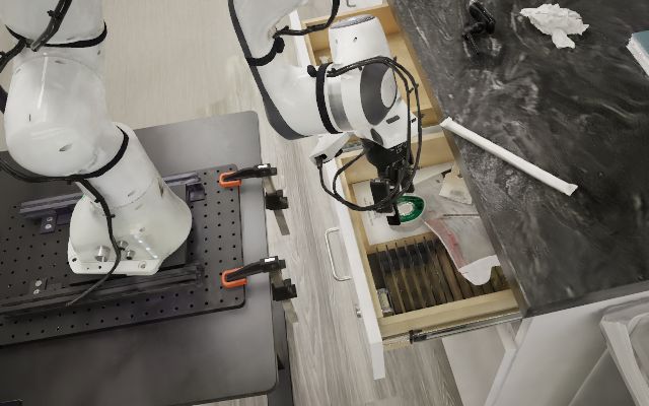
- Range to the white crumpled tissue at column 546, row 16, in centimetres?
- Approx. 103.8 centimetres
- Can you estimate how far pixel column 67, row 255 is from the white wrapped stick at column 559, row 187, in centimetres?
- Approx. 84.5 centimetres
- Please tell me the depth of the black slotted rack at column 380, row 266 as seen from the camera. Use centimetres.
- Approx. 97.2 centimetres
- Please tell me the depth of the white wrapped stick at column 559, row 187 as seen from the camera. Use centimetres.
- Approx. 85.9 centimetres
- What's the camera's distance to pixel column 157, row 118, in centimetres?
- Approx. 231.4 centimetres
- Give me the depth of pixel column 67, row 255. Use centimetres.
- Approx. 102.8 centimetres
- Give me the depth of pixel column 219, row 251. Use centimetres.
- Approx. 99.5 centimetres
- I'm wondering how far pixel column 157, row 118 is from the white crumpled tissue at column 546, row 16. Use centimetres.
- Approx. 167.4 centimetres
